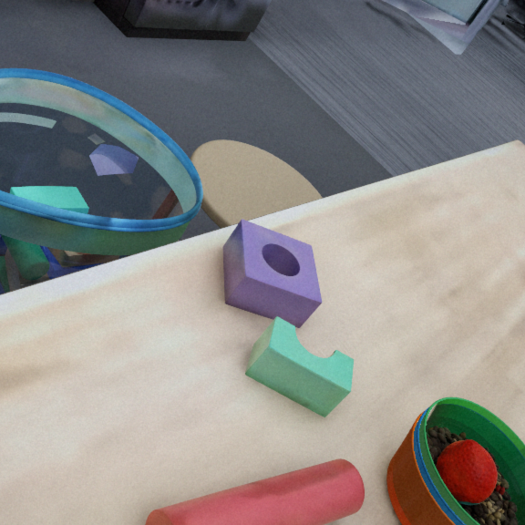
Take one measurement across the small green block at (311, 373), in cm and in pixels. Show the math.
Physical span ≈ 8.4 cm
Opposite edges: (255, 342), (347, 393)
Span in pixels = sqrt((347 - 255)^2 + (393 - 342)^2) = 105 px
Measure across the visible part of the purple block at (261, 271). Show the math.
Physical span ≈ 9.4 cm
Opposite edges: (223, 257), (320, 294)
Span in pixels = sqrt((320 - 223)^2 + (294 - 257)^2) = 104 px
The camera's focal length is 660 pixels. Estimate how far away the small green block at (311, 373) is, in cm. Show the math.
Distance from the camera = focal length * physical span / span in pixels = 660 * 8.4 / 105 = 52.8 cm
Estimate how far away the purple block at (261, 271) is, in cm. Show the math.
Distance from the camera = focal length * physical span / span in pixels = 660 * 9.4 / 104 = 59.7 cm
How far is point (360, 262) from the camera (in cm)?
72.8
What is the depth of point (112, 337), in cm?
48.5
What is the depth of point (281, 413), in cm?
51.6
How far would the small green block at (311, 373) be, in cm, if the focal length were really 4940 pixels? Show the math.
Distance from the camera = focal length * physical span / span in pixels = 4940 * 8.4 / 105 = 395.2 cm
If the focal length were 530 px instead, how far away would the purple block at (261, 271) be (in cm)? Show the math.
Distance from the camera = focal length * physical span / span in pixels = 530 * 9.4 / 104 = 47.9 cm
